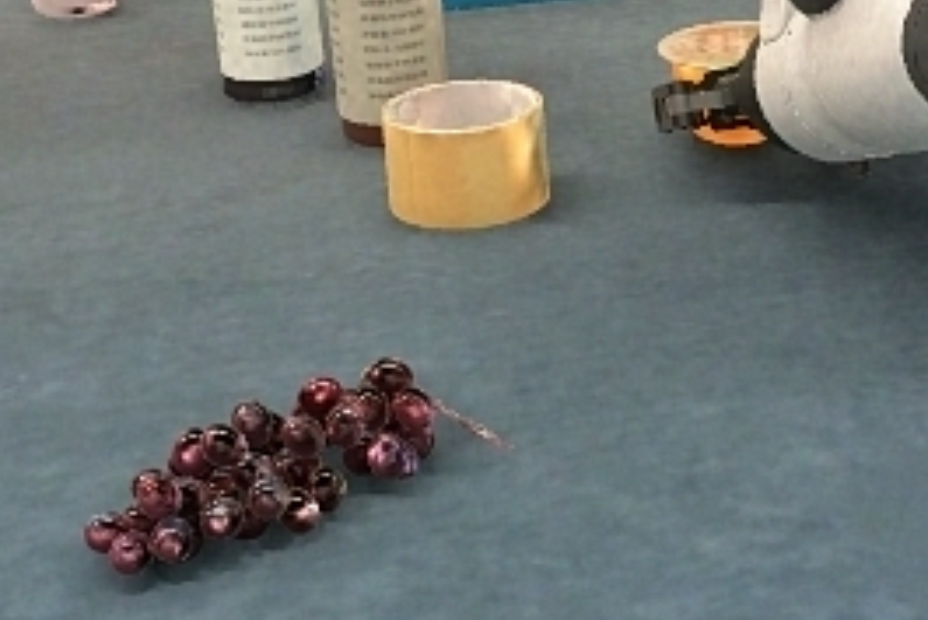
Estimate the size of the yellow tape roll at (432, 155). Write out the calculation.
True size ≈ 8.7 cm
Opposite edges: (385, 161), (545, 147)
Size in the image = √((545 − 385)² + (161 − 147)²) = 161 px
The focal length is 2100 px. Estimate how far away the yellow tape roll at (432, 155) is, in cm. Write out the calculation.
Distance = focal length × true size / size in the image = 2100 × 8.7 / 161 = 113.5 cm
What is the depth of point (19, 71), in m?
1.436
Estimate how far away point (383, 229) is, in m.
1.130
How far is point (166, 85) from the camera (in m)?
1.387
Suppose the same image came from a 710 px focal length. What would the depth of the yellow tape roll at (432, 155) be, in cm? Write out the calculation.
Distance = focal length × true size / size in the image = 710 × 8.7 / 161 = 38.4 cm
